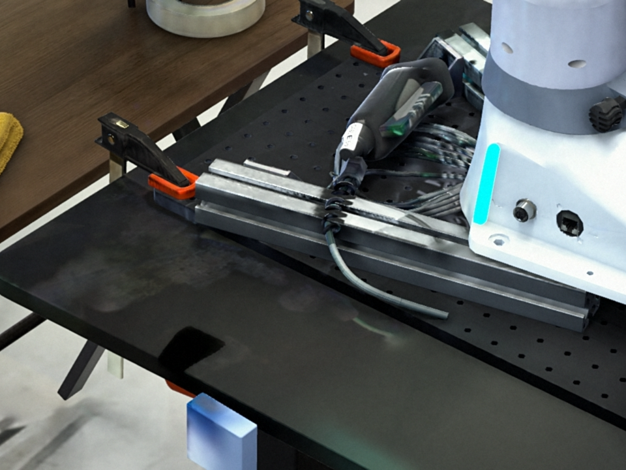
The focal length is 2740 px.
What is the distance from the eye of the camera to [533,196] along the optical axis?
81.41 inches

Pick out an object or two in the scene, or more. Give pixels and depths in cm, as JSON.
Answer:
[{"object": "dark grey handheld controller", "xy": [422, 90], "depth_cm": 226.8}, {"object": "tape roll", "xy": [167, 18], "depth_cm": 257.4}]

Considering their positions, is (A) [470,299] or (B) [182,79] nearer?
(A) [470,299]

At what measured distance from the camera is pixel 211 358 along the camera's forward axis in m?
2.067

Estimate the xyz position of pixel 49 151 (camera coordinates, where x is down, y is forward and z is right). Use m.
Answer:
(-0.073, 2.418, -0.233)

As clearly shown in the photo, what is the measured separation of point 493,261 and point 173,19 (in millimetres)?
592

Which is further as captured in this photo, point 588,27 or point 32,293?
point 32,293

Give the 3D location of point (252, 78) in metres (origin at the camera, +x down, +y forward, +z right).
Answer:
(-0.145, 2.541, -0.056)

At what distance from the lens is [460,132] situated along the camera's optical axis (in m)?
2.283

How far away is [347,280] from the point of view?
2134 millimetres

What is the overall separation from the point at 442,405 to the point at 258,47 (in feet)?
2.071

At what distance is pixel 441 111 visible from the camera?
7.669 feet

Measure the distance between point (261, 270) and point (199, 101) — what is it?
0.363 meters

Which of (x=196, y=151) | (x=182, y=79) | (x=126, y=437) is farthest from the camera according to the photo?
(x=126, y=437)

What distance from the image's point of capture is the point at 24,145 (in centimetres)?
242.6

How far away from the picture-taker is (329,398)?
6.664ft

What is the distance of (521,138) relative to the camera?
2055 millimetres

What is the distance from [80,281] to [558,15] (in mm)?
438
